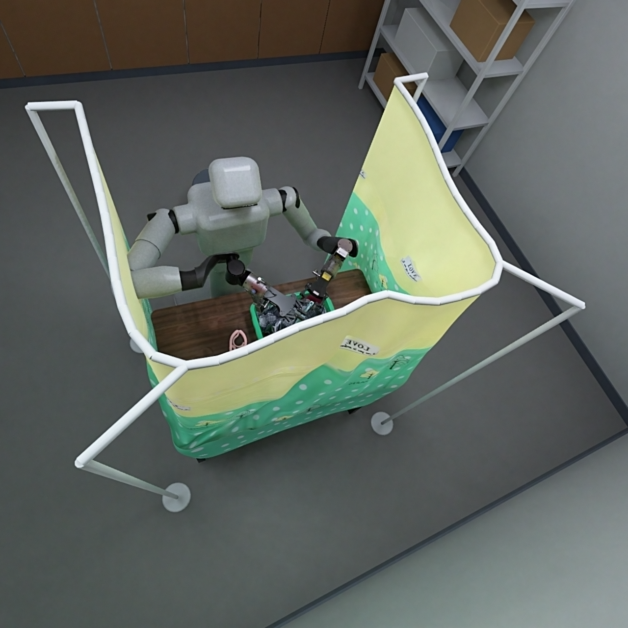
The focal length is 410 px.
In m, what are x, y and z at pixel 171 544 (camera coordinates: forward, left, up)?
(2.048, 0.703, -1.137)

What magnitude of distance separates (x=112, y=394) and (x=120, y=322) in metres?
0.441

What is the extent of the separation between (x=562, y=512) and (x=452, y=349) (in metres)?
1.222

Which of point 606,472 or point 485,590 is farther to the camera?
point 606,472

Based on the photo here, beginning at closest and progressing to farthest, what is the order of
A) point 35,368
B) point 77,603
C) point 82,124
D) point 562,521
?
1. point 82,124
2. point 562,521
3. point 77,603
4. point 35,368

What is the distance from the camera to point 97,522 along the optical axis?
2029 millimetres

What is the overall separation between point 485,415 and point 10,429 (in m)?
2.718

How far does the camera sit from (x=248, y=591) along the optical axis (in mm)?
2024

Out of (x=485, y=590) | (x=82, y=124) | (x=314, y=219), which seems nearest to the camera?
(x=82, y=124)

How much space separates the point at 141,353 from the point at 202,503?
908mm

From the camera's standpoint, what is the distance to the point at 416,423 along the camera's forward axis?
2556 mm

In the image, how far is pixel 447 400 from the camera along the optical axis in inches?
104.82

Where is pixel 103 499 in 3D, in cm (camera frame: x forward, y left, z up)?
(207.6, 105.2, -92.6)

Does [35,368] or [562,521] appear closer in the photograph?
[562,521]

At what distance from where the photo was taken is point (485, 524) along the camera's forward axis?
2099mm

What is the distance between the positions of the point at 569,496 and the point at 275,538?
4.742 ft

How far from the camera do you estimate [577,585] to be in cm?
115.6

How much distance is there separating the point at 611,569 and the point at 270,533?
1.508 m

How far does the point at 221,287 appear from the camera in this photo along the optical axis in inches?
73.25

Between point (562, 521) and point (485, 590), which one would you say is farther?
point (562, 521)

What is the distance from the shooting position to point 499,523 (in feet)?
6.629

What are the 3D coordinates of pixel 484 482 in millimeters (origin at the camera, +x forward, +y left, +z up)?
(2476, -1014, -1006)

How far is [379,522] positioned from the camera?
2270mm
